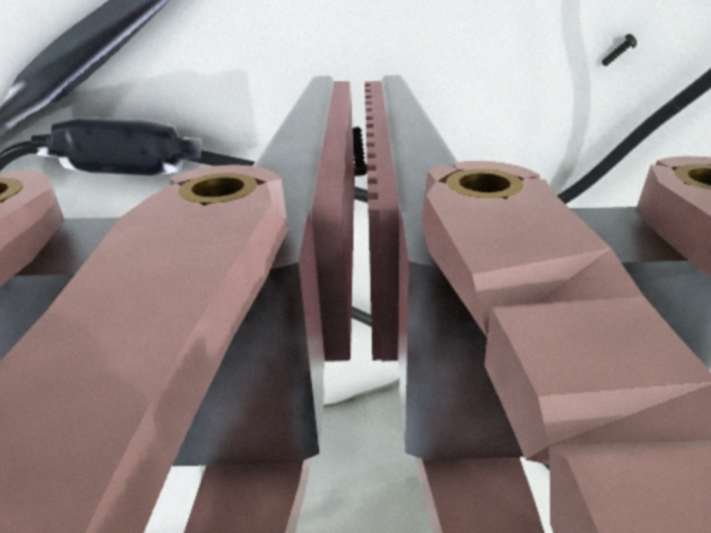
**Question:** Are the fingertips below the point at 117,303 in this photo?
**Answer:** No.

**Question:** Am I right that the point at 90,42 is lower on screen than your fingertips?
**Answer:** No.

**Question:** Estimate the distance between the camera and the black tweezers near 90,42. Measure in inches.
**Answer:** 5.3 in, roughly.

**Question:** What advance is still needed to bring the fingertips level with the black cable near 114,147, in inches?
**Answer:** 1.6 in along the approach axis.

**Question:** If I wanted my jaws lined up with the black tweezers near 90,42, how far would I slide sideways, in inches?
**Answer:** 2.6 in left, roughly.

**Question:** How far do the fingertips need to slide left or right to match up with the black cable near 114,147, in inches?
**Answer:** Close to 2.6 in left.

